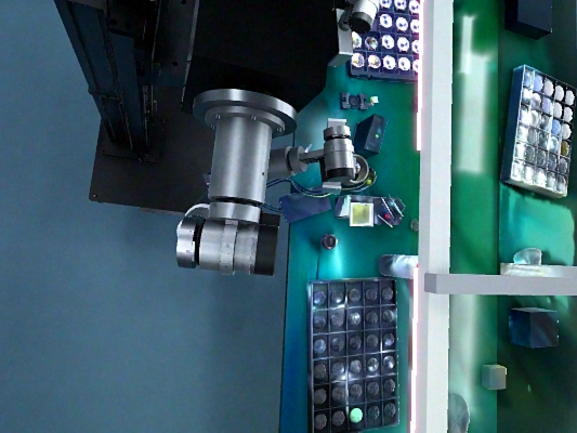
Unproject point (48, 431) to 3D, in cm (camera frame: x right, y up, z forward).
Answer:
(-93.7, -83.9, 158.3)

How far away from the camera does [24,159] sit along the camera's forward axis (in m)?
1.62

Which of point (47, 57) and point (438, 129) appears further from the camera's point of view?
point (47, 57)

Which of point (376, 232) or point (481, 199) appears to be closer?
point (376, 232)

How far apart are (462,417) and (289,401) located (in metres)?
0.60

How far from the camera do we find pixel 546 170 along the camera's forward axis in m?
1.45

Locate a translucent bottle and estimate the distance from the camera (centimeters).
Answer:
(397, 262), 114.0 centimeters

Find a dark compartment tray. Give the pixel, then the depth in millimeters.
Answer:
(348, 392), 1162 millimeters

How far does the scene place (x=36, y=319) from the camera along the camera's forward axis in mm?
1596

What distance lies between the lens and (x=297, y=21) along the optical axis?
541mm

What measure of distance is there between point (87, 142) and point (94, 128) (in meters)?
0.07

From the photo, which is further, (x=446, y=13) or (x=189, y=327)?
(x=189, y=327)

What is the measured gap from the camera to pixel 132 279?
1716 millimetres

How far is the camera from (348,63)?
125.2 centimetres

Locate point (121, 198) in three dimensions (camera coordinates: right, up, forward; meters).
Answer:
(-0.586, 0.063, 1.421)

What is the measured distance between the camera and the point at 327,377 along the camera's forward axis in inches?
45.56

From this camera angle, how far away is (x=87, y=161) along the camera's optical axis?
1692 mm

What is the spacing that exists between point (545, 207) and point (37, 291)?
6.560 ft

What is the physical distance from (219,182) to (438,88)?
401mm
